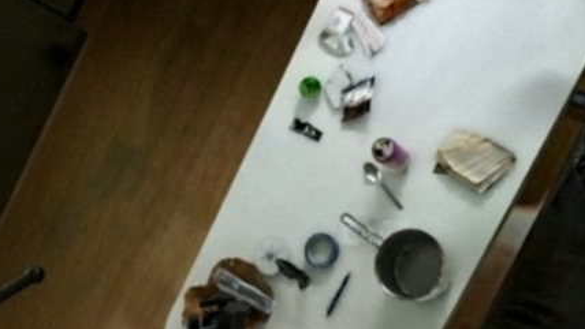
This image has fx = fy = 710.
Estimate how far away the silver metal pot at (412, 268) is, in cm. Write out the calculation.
True span ≈ 15.2 cm
Opposite edges: (385, 291), (399, 230)
Apparent span = √((399 − 385)² + (291 − 230)²) = 63 px
Distance from the camera = focal length × true span / apparent span = 710 × 15.2 / 63 = 171.3 cm
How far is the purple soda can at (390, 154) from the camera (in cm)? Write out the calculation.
True span ≈ 6.5 cm
Opposite edges: (382, 165), (398, 144)
Apparent span = √((398 − 382)² + (165 − 144)²) = 26 px
Distance from the camera = focal length × true span / apparent span = 710 × 6.5 / 26 = 177.5 cm
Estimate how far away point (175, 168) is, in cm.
319.7
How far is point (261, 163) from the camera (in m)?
2.073
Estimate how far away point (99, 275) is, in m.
3.350
